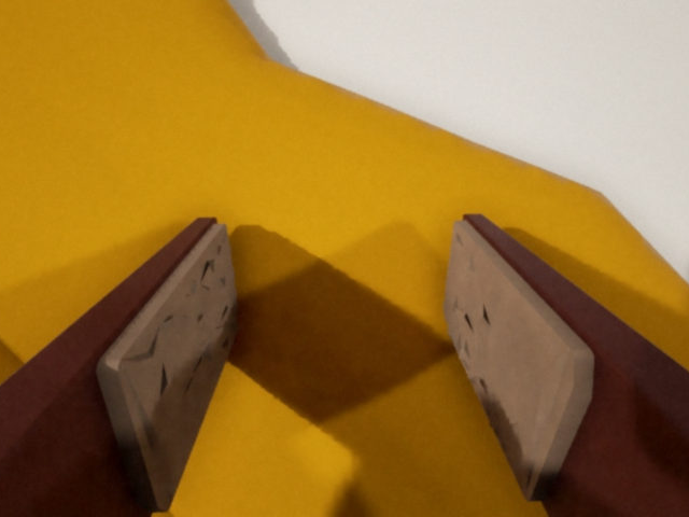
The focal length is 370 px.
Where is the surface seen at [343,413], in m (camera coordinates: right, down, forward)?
(0.000, 0.029, 0.071)

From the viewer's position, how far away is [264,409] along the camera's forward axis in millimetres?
71

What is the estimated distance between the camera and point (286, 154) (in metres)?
0.08

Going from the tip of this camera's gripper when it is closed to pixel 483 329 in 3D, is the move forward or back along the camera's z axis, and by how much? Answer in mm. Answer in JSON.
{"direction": "back", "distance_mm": 19}

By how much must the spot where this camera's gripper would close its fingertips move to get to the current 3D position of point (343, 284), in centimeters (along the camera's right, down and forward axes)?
(0.1, 0.2, 0.1)

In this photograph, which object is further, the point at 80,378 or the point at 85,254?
the point at 85,254

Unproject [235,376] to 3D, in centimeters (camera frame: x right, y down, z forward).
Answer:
(-2.1, 2.3, 7.3)

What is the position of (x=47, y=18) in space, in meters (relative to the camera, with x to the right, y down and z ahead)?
(-0.064, -0.052, 0.081)

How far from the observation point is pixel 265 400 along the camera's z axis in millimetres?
72

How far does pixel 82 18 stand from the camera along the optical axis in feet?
0.27

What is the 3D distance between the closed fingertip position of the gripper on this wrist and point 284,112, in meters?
0.04

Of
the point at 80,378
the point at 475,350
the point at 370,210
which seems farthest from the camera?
the point at 370,210

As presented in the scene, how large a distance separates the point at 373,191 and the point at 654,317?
69 millimetres

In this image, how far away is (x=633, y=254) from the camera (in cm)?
8.9

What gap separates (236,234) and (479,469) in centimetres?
6.5

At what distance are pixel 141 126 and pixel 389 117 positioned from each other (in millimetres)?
56

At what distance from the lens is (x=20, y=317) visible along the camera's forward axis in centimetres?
7.2

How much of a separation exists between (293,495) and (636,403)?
0.06 m

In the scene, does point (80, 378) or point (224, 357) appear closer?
point (80, 378)

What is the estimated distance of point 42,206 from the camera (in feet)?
0.24

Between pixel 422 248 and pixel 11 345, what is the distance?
0.08 metres

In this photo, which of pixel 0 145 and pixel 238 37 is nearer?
pixel 0 145

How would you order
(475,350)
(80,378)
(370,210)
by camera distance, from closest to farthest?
(80,378), (475,350), (370,210)

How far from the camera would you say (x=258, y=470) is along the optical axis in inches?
2.80

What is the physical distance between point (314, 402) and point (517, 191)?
66 millimetres

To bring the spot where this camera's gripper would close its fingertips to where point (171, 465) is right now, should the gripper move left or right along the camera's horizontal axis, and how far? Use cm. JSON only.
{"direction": "left", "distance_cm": 2.0}

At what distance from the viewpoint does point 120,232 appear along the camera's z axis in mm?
74
